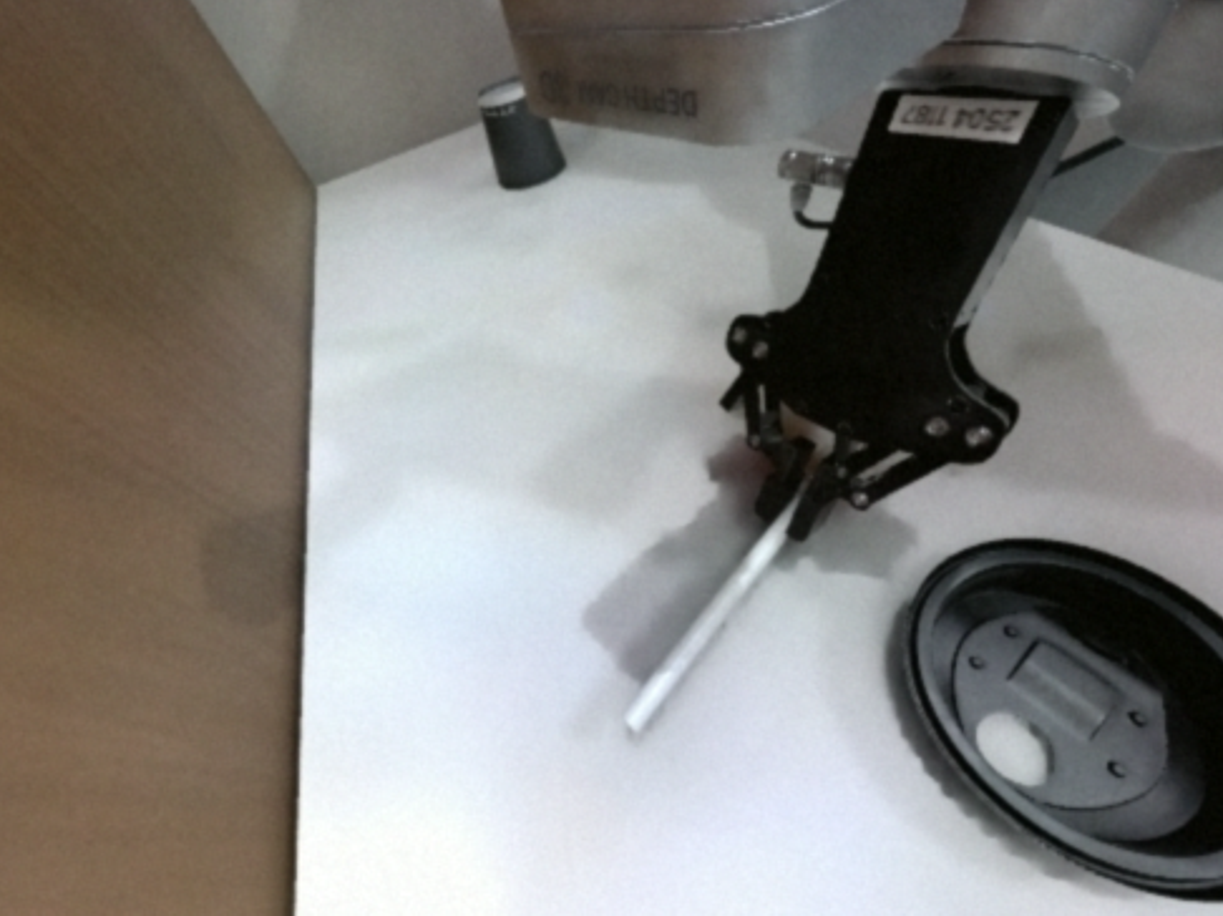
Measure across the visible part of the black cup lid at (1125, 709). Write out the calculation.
True span ~ 8.9 cm
Endpoints: (1037, 842), (1199, 598)
Span in pixels = sqrt((1199 - 1037)**2 + (842 - 598)**2) = 293 px
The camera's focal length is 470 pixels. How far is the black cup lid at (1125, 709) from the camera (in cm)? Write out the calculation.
Distance = focal length * true span / span in pixels = 470 * 8.9 / 293 = 14.3 cm
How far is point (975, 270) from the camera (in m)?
0.12
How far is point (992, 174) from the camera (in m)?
0.12
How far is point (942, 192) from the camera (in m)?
0.13
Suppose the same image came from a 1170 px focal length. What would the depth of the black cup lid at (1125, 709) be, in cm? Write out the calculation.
Distance = focal length * true span / span in pixels = 1170 * 8.9 / 293 = 35.5 cm
